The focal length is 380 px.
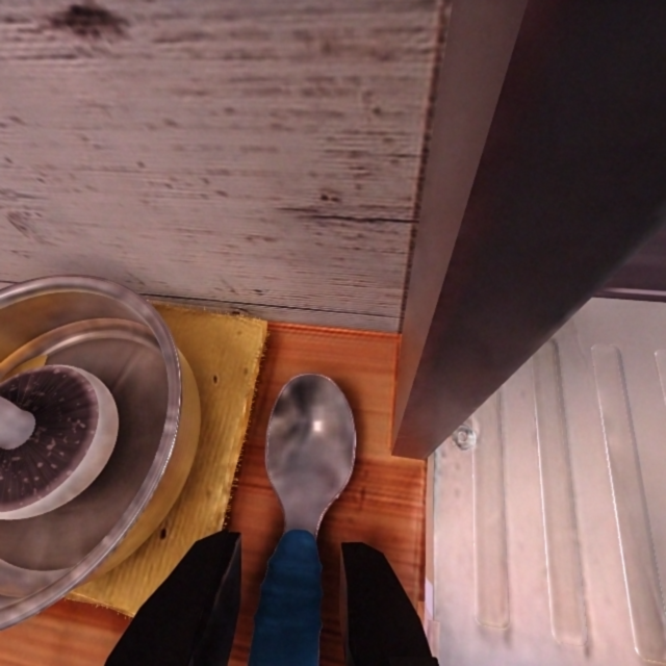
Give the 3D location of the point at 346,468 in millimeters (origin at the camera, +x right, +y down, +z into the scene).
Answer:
(4, 44, 126)

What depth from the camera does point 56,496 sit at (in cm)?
10.6

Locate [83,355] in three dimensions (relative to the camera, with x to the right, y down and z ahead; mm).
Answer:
(-96, 9, 148)

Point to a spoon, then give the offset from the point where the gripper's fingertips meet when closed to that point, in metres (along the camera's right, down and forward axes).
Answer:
[310, 483], offset (0.004, -0.019, 0.020)

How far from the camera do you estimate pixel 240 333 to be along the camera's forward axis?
144 millimetres

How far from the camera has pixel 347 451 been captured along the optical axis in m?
0.128

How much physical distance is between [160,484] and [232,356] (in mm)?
49

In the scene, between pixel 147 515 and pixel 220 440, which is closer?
pixel 147 515

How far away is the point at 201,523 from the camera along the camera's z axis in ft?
0.391

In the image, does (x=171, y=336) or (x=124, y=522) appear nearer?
(x=124, y=522)

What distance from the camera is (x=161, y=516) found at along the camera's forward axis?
0.114 meters

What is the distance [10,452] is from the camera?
0.107 m

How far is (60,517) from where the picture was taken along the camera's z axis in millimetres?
123

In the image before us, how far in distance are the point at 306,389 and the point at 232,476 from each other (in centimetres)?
3.8

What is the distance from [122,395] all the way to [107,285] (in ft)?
0.134

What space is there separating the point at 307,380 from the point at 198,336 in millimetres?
46

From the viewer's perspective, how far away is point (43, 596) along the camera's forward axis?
0.291 ft
